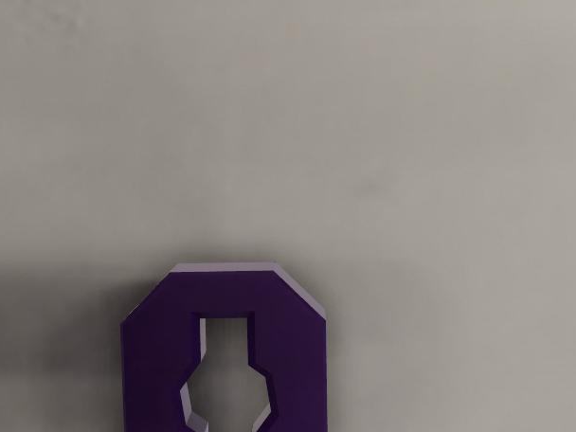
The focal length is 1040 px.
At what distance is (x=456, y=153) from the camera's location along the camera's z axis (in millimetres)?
124

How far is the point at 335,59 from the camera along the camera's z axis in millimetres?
123

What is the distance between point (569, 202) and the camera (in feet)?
0.410

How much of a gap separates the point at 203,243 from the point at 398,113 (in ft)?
0.093

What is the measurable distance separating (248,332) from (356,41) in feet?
0.133

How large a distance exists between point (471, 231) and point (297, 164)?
0.023 meters

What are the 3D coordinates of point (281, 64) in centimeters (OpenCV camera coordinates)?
(-0.1, -1.8, 12.3)

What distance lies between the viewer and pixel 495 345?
0.127 meters

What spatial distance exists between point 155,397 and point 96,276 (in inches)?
1.15

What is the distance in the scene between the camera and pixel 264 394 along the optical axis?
0.128 m

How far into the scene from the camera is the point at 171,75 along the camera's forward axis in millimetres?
124

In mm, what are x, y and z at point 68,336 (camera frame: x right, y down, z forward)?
(-27, 15, 127)

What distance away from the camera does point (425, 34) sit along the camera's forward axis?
0.403 ft

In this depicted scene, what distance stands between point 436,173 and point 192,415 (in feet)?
0.138

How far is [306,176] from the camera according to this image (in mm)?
125

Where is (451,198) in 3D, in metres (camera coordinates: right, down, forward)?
(0.020, -0.002, 0.125)

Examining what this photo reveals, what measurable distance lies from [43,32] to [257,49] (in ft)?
0.083

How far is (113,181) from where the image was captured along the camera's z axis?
0.410 ft
